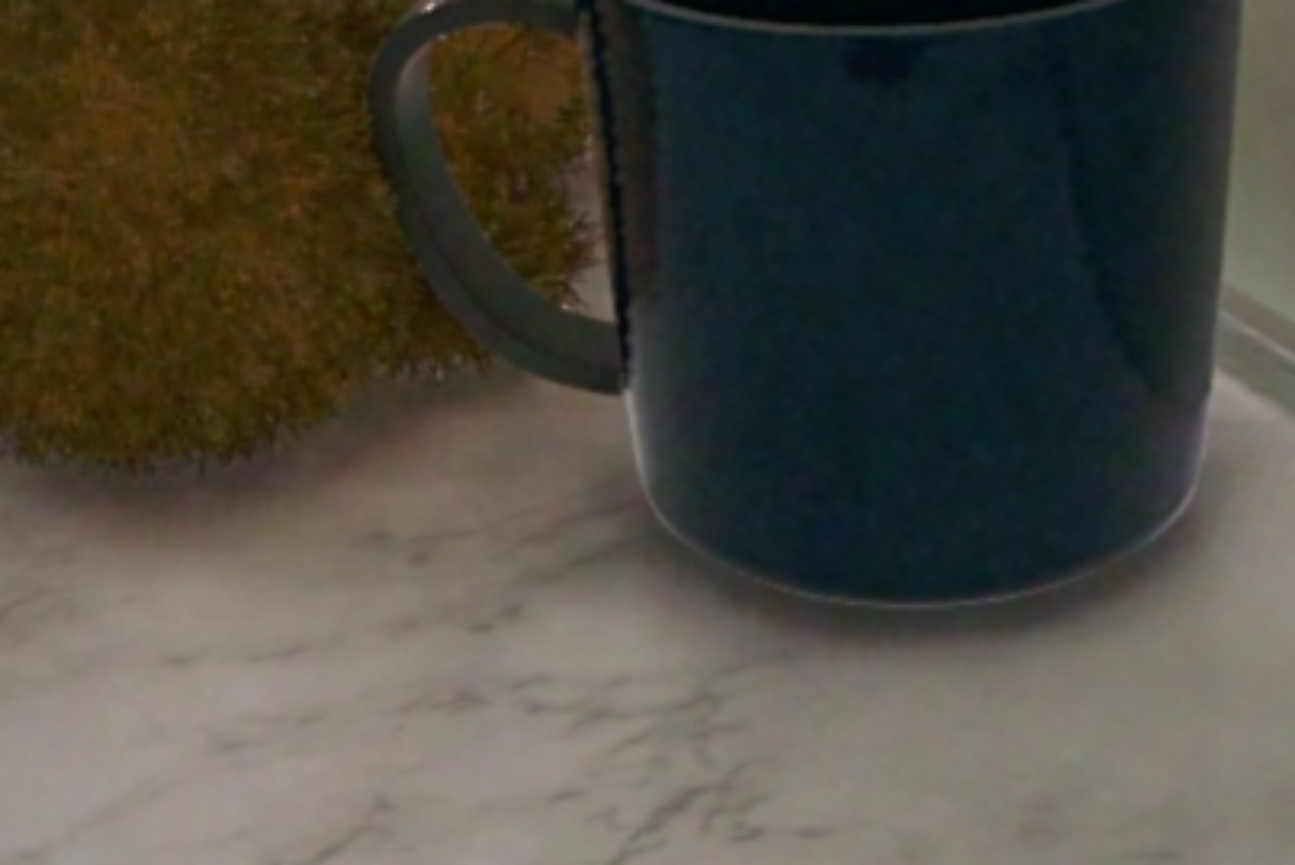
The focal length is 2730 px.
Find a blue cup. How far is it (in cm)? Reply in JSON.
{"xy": [821, 143], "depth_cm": 33.6}
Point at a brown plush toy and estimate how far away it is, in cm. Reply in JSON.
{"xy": [94, 130], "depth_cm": 38.4}
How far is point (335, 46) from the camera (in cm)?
39.6
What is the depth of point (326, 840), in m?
0.338
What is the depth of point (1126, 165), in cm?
34.1
